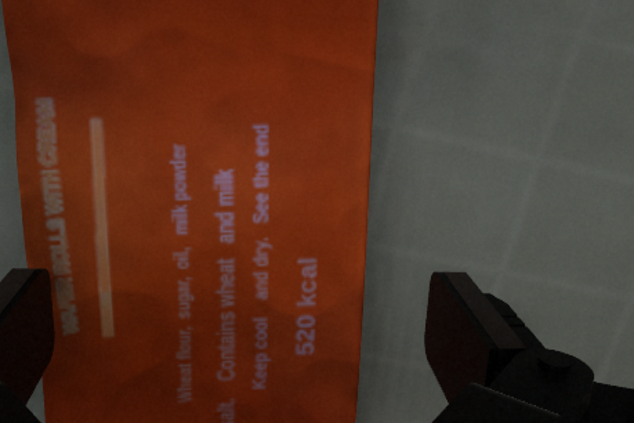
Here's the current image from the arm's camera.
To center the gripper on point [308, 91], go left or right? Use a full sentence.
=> Compared with the jaws, point [308, 91] is off to the right.
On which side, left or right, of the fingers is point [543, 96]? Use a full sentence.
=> To reach point [543, 96], the hand has to go right.
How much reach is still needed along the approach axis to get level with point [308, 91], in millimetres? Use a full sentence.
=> Ignoring sideways offset, point [308, 91] is ahead of the fingertips along the approach axis by 8 mm.
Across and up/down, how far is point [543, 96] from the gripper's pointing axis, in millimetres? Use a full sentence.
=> The sideways and vertical offset from the gripper's axis to point [543, 96] is 92 mm to the right and 39 mm up.
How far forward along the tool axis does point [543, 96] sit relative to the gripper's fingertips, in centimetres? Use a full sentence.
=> The axial distance from the jaws to point [543, 96] is 5.7 cm.
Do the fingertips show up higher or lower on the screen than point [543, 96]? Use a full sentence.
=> The fingertips are lower in the picture.
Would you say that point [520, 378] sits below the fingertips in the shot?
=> Yes.
